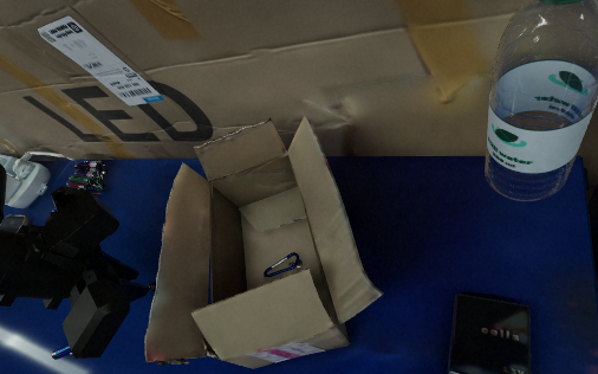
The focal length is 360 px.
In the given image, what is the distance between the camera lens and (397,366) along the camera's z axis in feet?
1.025

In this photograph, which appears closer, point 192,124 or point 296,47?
point 296,47

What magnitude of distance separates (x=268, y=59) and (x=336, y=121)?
0.352 ft

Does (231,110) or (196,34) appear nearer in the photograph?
(196,34)

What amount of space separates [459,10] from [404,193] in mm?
188

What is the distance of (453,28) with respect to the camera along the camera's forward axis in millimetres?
267

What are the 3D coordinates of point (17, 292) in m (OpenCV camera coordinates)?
(-0.255, 0.095, 0.308)

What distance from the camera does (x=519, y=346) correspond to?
0.272 metres

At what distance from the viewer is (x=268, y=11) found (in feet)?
0.931

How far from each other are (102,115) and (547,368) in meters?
0.592

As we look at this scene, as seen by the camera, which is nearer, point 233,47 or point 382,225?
point 233,47

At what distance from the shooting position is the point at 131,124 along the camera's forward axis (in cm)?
52.0

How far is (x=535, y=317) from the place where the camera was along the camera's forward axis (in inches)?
11.59

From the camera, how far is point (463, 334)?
0.948 feet

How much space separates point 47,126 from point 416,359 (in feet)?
2.221

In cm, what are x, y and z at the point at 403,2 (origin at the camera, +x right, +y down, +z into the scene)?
(7.3, -13.0, 25.6)

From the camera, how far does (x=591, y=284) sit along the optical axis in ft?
0.959
